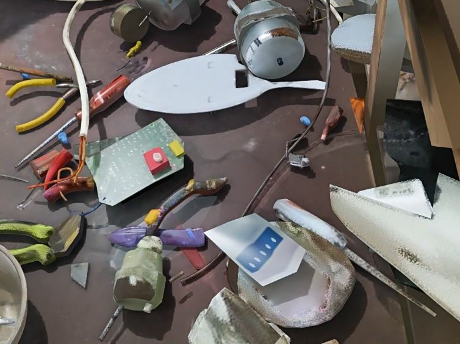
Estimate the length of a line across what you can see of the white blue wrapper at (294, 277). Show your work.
Physical span ≈ 15.6 cm
Edges: (231, 221), (335, 314)
Span in the image = √((335 − 231)² + (314 − 221)²) = 140 px
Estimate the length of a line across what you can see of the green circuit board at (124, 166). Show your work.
Physical span ≈ 7.3 cm
Edges: (112, 144), (140, 194)
Span in the image = √((140 − 112)² + (194 − 144)²) = 57 px
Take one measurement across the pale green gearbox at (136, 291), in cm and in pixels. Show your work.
Physical span ≈ 5.4 cm
Edges: (114, 285), (162, 298)
Span in the image = √((162 − 114)² + (298 − 285)²) = 50 px
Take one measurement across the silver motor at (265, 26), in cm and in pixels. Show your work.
Physical span ≈ 10.0 cm
Edges: (250, 70), (275, 1)
Span in the image = √((275 − 250)² + (70 − 1)²) = 73 px
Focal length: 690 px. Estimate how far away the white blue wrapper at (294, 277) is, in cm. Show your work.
Distance = focal length × physical span ÷ span in the image = 690 × 15.6 ÷ 140 = 76.9 cm
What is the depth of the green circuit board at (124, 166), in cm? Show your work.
Distance = focal length × physical span ÷ span in the image = 690 × 7.3 ÷ 57 = 88.4 cm
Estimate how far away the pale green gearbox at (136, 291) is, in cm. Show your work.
Distance = focal length × physical span ÷ span in the image = 690 × 5.4 ÷ 50 = 74.5 cm
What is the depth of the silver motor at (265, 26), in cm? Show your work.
Distance = focal length × physical span ÷ span in the image = 690 × 10.0 ÷ 73 = 94.5 cm
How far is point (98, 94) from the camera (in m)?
0.90
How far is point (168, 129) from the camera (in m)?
0.86
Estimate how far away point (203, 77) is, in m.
0.90
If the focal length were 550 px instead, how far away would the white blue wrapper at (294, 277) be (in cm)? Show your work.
Distance = focal length × physical span ÷ span in the image = 550 × 15.6 ÷ 140 = 61.3 cm
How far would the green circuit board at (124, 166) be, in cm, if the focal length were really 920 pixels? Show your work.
Distance = focal length × physical span ÷ span in the image = 920 × 7.3 ÷ 57 = 117.8 cm
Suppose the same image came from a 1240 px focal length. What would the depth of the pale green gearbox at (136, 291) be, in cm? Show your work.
Distance = focal length × physical span ÷ span in the image = 1240 × 5.4 ÷ 50 = 133.9 cm
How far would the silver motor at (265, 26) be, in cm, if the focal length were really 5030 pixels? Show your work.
Distance = focal length × physical span ÷ span in the image = 5030 × 10.0 ÷ 73 = 689.0 cm
